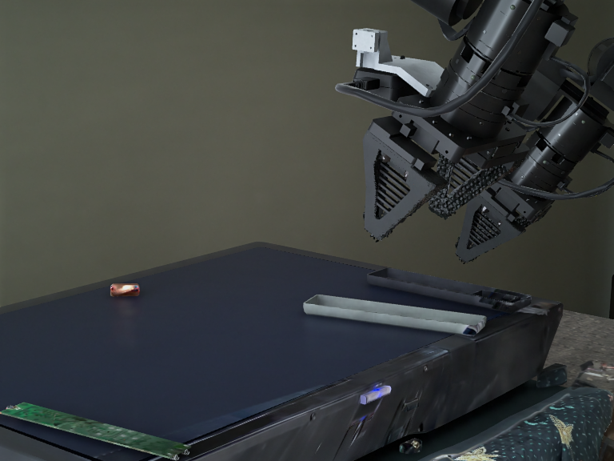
### The long dark gray tray at column 503, row 302 is how far from the camera? Measure in m. No need to be exact. Use a full sentence.
The distance between the lens and the long dark gray tray at column 503, row 302 is 1.6 metres.

### How much is the distance from the long pale gray tray at column 459, row 325 to the long dark gray tray at column 503, row 302? Measure in m. No need to be exact. Use a full sentence.
Between the long pale gray tray at column 459, row 325 and the long dark gray tray at column 503, row 302, the distance is 0.1 metres.

### i need the depth for the surface at column 103, row 309
Measure in m. No need to be exact. Use a full sentence.
The range from the camera to the surface at column 103, row 309 is 1.6 metres.

### What is the distance between the camera and the copper capacitor at column 122, row 286? Measure in m. No need to be exact. Use a full sentence.
The copper capacitor at column 122, row 286 sits 1.6 metres from the camera.

